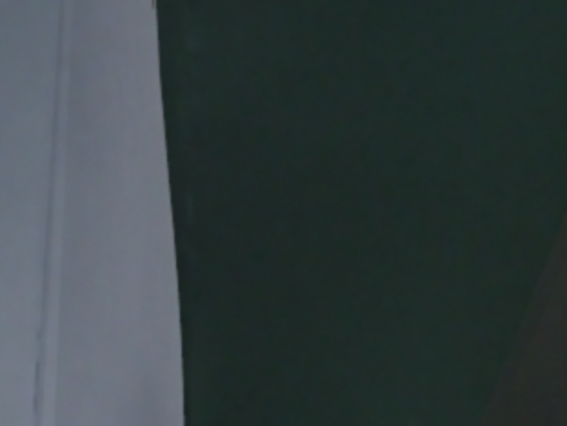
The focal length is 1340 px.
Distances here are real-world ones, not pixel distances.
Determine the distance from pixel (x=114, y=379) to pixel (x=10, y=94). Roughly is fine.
About 1 inch.
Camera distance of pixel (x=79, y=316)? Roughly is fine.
About 4 inches.
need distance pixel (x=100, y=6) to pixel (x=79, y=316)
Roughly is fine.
About 1 inch.
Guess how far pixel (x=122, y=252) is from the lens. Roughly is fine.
About 5 inches.
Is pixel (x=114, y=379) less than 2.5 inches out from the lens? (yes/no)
No.
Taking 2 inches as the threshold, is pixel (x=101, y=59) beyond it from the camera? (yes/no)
Yes.
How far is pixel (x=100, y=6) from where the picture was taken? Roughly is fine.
About 4 inches.
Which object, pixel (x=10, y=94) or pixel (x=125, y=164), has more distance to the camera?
Pixel (x=125, y=164).
